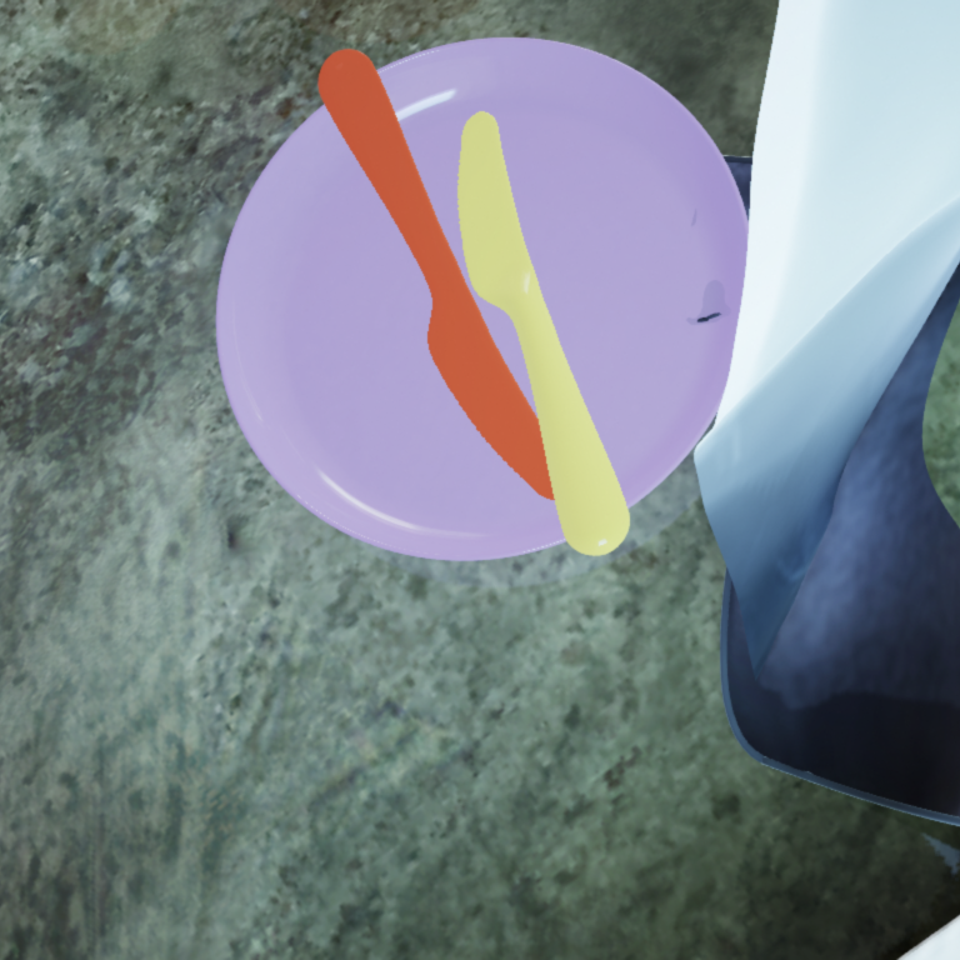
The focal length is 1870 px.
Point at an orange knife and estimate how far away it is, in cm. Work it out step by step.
Position in the image: (460, 325)
Endpoints: (330, 55), (530, 486)
Size in the image = sqrt((530 - 330)^2 + (486 - 55)^2) = 475 px
Actual size: about 16.6 cm
Distance = focal length * actual size / size in the image = 1870 * 16.6 / 475 = 65.4 cm
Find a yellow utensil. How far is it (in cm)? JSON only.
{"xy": [501, 264], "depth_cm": 63.6}
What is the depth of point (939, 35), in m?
0.227
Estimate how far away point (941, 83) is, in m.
0.255
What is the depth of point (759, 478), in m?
0.540
